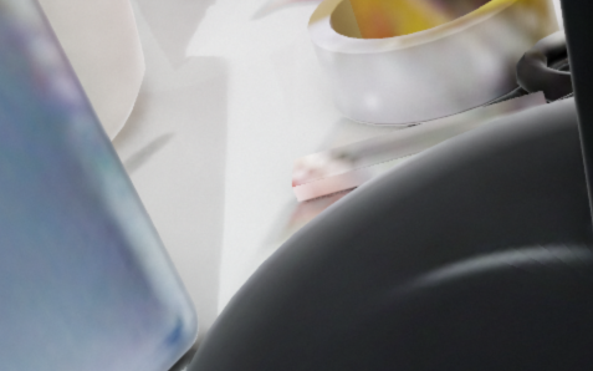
Tell me the distance between the camera and the surface at 465,133.
=> Somewhere near 0.239 m.
Work out how much farther the tape roll located at 412,59 lies from the camera than the surface at 296,359 does.
=> Looks like 0.109 m.
Estimate the real-world distance between the surface at 533,157 and the tape roll located at 412,59.
=> Around 0.086 m.
Is the surface at 524,323 located more distant from the camera compared to the surface at 557,110? Reply YES or NO.
=> NO
Under 0.26 m from the camera, the surface at 501,260? Reply YES or NO.
=> YES
Give an estimate of the distance between the surface at 11,45 and the surface at 465,133.
=> ~0.097 m
distance from the surface at 524,323 to the surface at 296,359?
=> Approximately 0.039 m.
